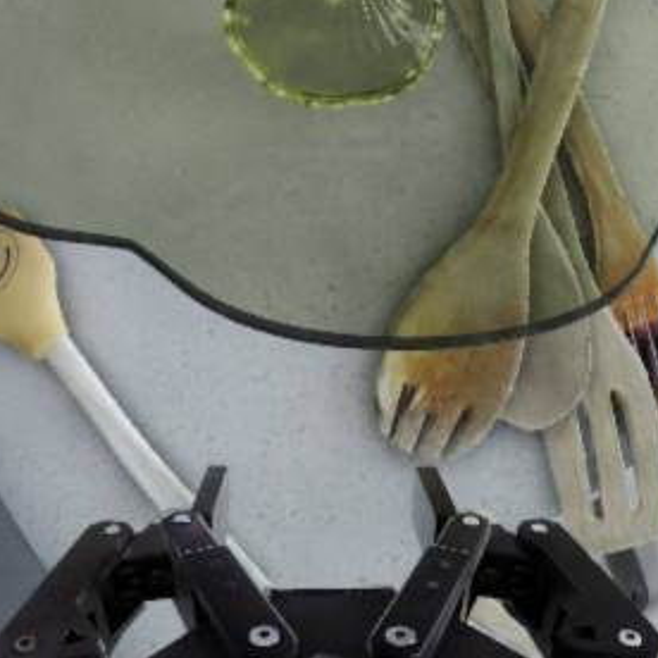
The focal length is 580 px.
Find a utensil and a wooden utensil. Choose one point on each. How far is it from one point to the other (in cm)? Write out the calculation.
Utensil: pixel (15, 303), depth ≈ 24.3 cm
Wooden utensil: pixel (470, 389), depth ≈ 24.5 cm
Difference across the image ≈ 20.9 cm
Depth difference = 24.5 - 24.3 = 0.2 cm
Distance = sqrt(difference across the image^2 + depth difference^2) = sqrt(20.9^2 + 0.2^2) = 20.9 cm
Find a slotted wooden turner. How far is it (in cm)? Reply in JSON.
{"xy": [561, 442], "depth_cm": 25.3}
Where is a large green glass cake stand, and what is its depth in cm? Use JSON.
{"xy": [363, 149], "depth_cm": 13.5}
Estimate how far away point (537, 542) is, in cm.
14.0
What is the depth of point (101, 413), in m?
0.250
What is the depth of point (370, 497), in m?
0.265
